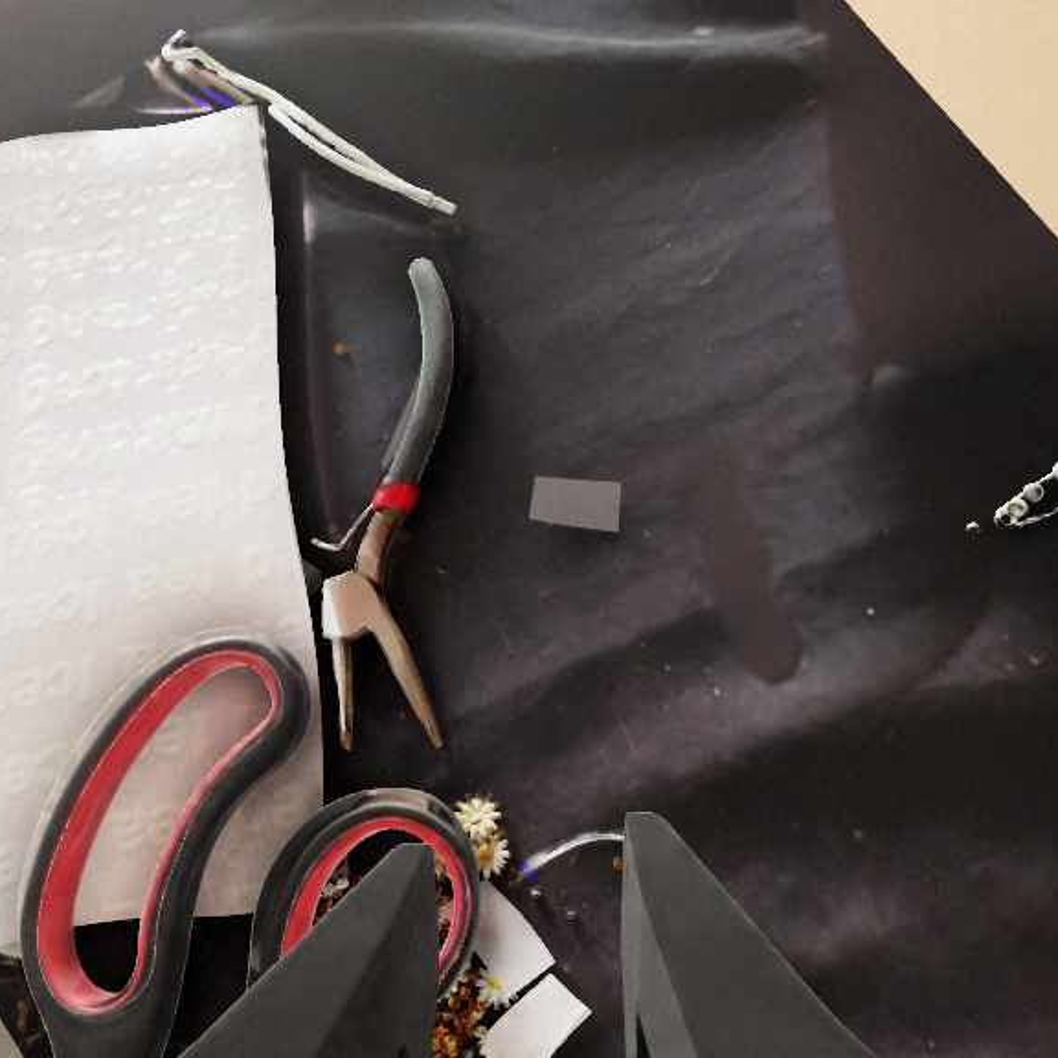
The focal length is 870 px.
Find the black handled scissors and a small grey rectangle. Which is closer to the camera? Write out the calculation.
Black handled scissors: at (43, 895), depth ≈ 17.3 cm
Small grey rectangle: at (566, 495), depth ≈ 19.8 cm
Comparison: 17.3 < 19.8
Closer: black handled scissors
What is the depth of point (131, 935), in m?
0.19
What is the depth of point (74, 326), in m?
0.22
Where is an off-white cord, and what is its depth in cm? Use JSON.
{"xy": [171, 54], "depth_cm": 24.3}
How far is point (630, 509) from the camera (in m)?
0.20
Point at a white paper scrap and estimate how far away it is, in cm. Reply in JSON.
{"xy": [502, 943], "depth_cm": 17.4}
